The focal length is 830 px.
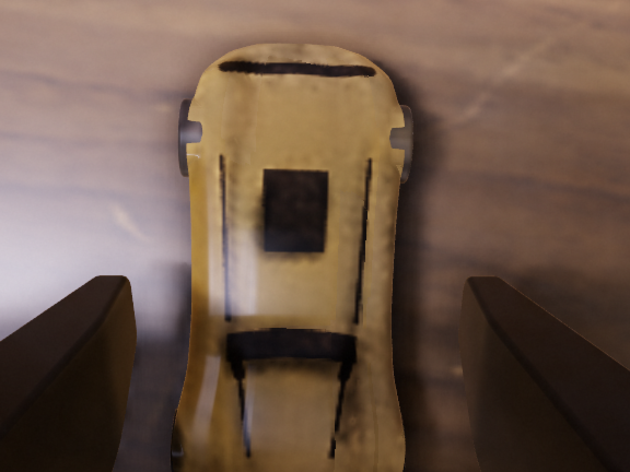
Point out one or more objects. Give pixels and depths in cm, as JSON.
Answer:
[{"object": "yellow toy car", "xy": [302, 301], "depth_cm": 11.0}]

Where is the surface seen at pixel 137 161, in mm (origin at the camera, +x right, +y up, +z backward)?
(-26, 11, -121)

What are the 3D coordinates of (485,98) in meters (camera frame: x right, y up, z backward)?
(0.025, 0.020, -0.124)

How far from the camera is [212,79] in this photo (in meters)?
0.112

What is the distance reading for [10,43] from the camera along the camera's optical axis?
0.120 m

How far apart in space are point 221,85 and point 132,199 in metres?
0.023

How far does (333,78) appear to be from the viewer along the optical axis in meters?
0.115

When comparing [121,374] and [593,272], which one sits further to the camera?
[593,272]

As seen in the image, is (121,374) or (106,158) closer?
(121,374)

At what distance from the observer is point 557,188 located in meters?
0.125

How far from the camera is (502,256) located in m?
0.124

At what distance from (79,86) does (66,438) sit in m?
0.058

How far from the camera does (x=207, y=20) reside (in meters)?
0.122

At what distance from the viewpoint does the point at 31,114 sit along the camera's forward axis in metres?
0.120

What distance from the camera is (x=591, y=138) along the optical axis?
125mm

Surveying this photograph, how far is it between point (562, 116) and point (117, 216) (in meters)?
0.068

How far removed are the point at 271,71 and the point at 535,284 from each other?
50mm
